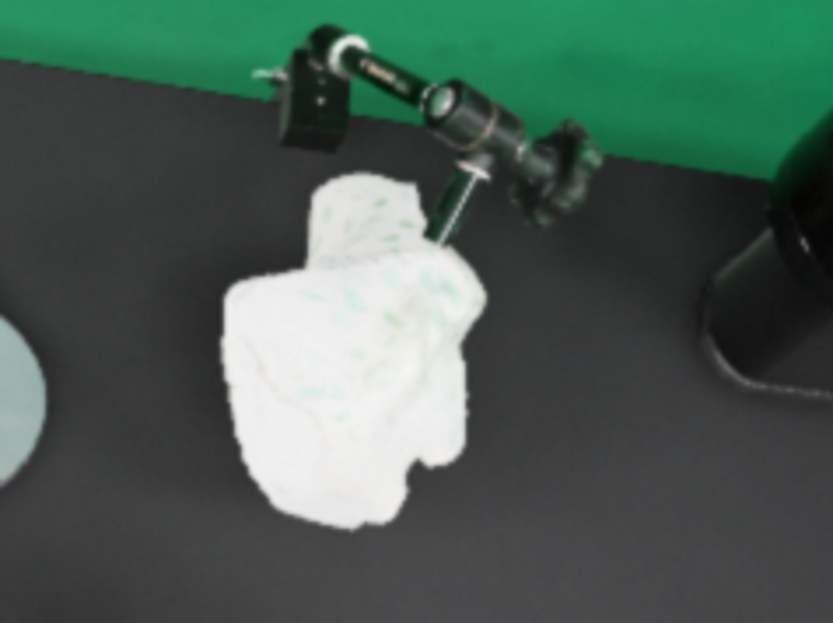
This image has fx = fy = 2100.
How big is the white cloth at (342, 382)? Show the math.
True size: about 25.1 cm
Edge pixels: (322, 522), (374, 175)
Size in pixels = sqrt((374 - 322)^2 + (522 - 175)^2) = 351 px
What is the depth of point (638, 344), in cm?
158.3
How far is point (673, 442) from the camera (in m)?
1.567
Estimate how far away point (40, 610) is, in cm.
146.9
